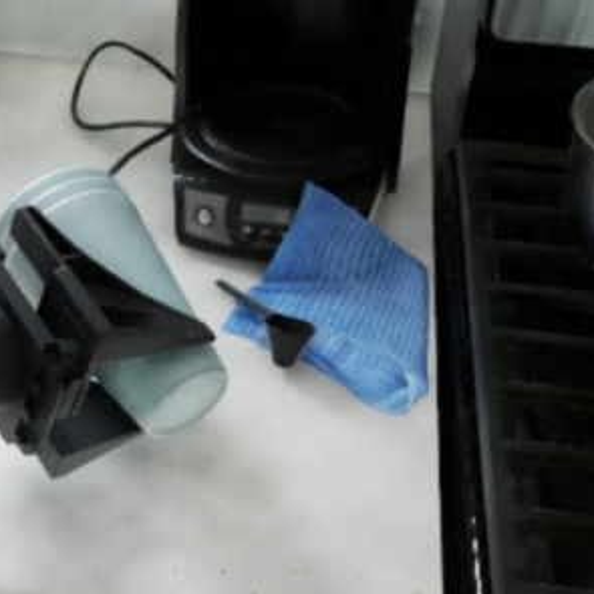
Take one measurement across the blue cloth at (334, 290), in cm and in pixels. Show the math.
Real span: about 13.3 cm
Edges: (275, 252), (428, 351)
Apparent span = sqrt((428 - 275)^2 + (351 - 252)^2) = 182 px
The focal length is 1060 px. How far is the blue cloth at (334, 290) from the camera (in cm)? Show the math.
Depth = focal length * real span / apparent span = 1060 * 13.3 / 182 = 77.5 cm
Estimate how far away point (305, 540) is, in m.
0.596
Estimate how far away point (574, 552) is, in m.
0.611
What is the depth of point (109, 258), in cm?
59.0
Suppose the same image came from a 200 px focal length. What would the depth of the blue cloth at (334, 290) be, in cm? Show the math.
Depth = focal length * real span / apparent span = 200 * 13.3 / 182 = 14.6 cm
